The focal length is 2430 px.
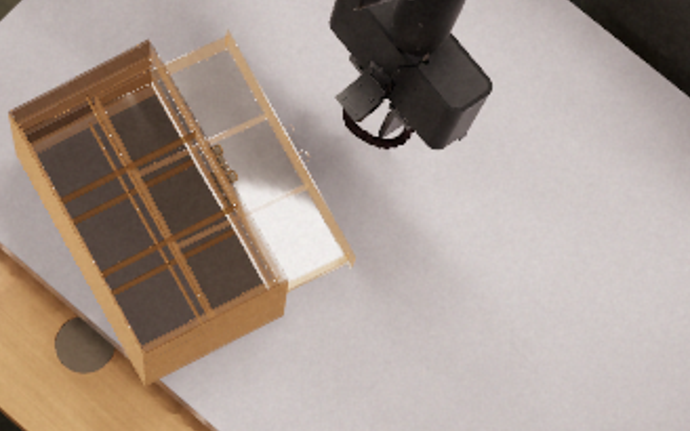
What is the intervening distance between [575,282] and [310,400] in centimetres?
24.9

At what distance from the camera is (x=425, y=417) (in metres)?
2.021

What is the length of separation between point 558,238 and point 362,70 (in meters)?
0.246

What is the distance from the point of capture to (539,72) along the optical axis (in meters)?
2.127

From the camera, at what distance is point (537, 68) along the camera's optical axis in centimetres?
212.8

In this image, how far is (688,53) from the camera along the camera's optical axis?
7.861ft

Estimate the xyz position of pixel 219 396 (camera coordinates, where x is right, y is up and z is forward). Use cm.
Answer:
(-10.4, -15.0, 201.6)

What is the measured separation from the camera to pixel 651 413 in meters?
2.034

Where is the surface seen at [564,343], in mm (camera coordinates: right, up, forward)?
(186, -108, 2049)

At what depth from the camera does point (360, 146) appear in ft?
6.871

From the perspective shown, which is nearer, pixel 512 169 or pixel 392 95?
pixel 392 95

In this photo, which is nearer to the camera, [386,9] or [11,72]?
[386,9]

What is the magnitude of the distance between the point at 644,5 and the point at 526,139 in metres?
0.300

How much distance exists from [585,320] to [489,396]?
0.352 ft

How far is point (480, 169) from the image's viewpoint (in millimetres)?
2094

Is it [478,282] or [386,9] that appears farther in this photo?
[478,282]

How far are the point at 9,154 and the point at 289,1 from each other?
0.922ft

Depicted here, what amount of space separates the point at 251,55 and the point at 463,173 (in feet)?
0.696

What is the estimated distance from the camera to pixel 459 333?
204.6 centimetres

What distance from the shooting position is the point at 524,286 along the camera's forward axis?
6.768ft

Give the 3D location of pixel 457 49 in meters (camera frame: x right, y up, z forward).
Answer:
(0.088, 0.130, 1.892)
